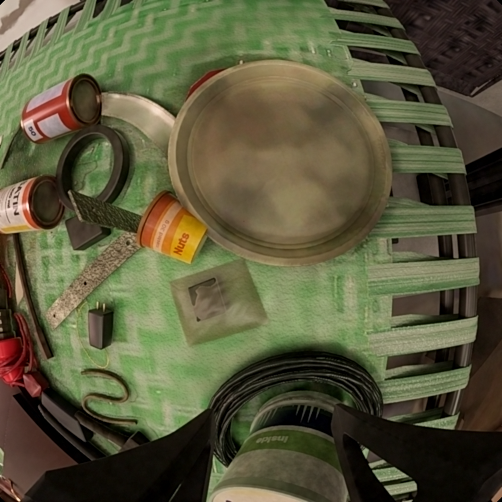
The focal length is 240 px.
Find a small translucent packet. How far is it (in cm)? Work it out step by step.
Pixel: (206, 317)
Edges: (207, 269), (229, 335)
Size in the image = sqrt((229 - 207)^2 + (335 - 269)^2) = 70 px
Real size ≈ 6.9 cm
Distance from the camera = focal length * real size / size in the image = 240 * 6.9 / 70 = 23.7 cm
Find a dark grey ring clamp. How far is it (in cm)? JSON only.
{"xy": [63, 166], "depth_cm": 22.7}
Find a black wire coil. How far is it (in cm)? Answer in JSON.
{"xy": [243, 381], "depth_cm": 20.8}
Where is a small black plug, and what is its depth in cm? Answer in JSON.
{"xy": [97, 334], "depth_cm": 21.7}
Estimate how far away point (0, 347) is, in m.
0.190
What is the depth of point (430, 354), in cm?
67.3
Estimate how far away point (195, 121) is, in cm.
21.5
